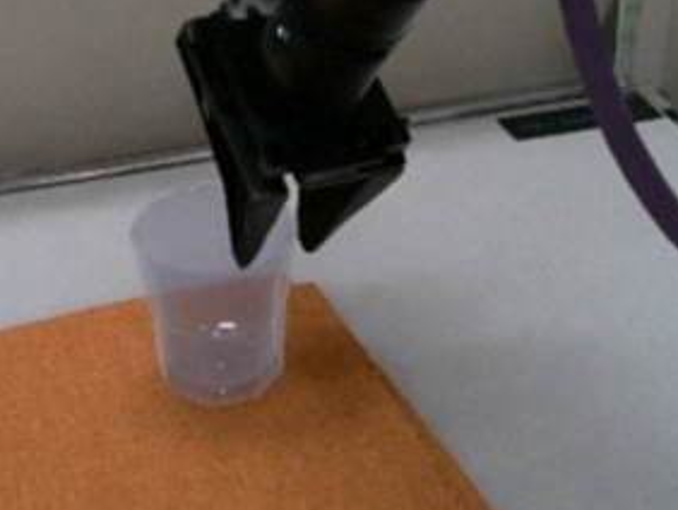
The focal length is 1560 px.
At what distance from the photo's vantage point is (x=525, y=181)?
103.8cm

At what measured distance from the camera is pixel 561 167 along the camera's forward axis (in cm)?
105.6

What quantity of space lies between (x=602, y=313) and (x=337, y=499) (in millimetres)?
238

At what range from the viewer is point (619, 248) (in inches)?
38.02

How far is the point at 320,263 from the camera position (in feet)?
3.105

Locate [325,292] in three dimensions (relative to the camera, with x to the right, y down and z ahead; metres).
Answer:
(-0.008, 0.022, 0.918)

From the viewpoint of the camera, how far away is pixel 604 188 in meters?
1.031

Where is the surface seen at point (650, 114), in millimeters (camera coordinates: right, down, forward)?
(215, -97, 1125)

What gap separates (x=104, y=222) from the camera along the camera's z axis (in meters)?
0.988

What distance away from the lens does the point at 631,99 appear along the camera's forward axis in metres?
1.144

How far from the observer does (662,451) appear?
79.7 cm
